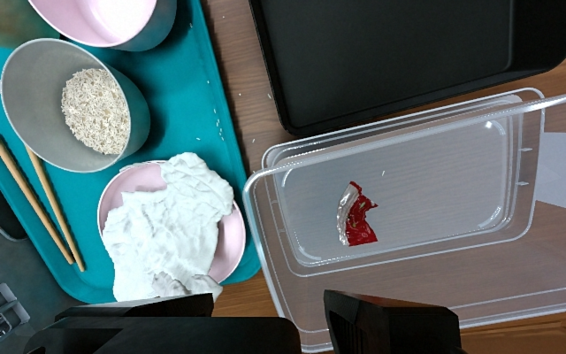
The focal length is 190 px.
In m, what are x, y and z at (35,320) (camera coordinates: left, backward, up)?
(0.325, -0.252, -0.189)

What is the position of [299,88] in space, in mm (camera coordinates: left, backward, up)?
(-19, -219, 102)

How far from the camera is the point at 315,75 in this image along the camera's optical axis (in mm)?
216

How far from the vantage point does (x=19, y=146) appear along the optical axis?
0.24 metres

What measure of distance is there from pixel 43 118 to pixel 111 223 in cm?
13.2

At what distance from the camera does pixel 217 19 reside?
0.21 meters

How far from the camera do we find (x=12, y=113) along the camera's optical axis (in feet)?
0.60

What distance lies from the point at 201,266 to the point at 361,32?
0.32m

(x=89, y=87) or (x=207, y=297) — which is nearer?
(x=207, y=297)

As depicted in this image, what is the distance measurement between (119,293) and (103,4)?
33.1 centimetres

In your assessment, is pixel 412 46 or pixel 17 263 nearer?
pixel 412 46

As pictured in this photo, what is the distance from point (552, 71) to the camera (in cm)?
21.3

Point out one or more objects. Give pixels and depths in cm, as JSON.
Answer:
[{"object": "white crumpled napkin", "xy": [166, 243], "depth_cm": 22.9}, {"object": "grey bowl", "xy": [36, 75], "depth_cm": 18.9}, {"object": "wooden chopstick", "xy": [6, 153], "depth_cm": 23.6}, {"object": "rice", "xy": [104, 118], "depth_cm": 21.7}]

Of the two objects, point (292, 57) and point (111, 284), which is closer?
point (292, 57)

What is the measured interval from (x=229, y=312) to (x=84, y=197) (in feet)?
0.88

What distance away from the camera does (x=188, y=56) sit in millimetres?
210

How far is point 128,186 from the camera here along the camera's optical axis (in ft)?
0.80

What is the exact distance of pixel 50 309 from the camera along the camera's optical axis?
0.27 metres
